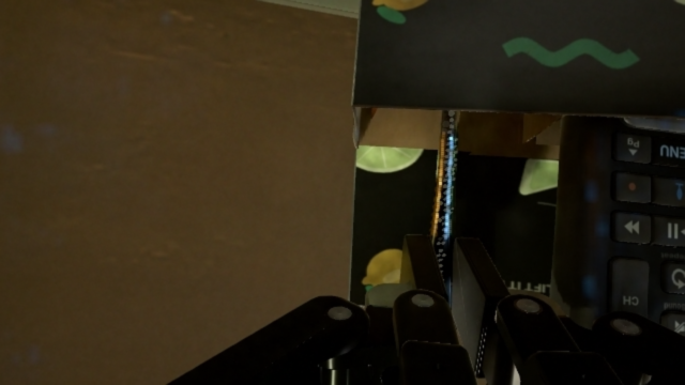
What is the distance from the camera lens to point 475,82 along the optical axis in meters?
0.145

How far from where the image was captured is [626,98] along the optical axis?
0.460ft

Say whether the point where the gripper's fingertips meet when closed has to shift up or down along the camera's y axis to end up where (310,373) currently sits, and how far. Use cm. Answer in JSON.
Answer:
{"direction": "down", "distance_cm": 1.8}

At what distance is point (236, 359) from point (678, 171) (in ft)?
0.397

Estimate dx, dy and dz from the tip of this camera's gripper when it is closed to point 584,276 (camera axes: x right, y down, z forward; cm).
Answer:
(3.2, 0.0, -2.3)

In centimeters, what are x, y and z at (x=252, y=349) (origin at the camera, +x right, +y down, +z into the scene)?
(-1.6, 2.8, 10.5)

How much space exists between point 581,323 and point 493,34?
7.5cm

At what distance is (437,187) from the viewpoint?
16.8cm

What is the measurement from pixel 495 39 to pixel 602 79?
0.027 meters

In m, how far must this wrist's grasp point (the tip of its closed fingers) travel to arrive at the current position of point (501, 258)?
0.032

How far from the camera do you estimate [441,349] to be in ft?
0.323

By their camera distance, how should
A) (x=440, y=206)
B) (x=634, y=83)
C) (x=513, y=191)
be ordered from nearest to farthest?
(x=634, y=83)
(x=440, y=206)
(x=513, y=191)

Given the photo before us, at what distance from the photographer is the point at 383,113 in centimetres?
20.3

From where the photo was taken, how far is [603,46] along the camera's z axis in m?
0.142

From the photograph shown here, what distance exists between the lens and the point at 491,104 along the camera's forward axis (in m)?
0.144

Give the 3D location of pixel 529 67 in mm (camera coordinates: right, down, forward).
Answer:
(46, -31, 144)

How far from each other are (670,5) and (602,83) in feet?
0.082

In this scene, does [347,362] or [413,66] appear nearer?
[347,362]

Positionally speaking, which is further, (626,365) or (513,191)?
(513,191)

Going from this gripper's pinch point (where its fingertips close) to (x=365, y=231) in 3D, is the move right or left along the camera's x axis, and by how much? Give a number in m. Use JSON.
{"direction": "left", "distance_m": 0.020}

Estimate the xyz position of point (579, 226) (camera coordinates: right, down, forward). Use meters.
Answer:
(0.061, 0.009, 0.150)

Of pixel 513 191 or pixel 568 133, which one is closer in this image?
pixel 568 133

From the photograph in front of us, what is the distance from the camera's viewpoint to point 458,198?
0.644 feet

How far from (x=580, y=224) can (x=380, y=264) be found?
0.070 meters

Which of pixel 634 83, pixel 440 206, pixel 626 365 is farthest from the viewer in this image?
pixel 440 206

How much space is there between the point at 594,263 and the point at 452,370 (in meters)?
0.070

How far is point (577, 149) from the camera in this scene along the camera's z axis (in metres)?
0.154
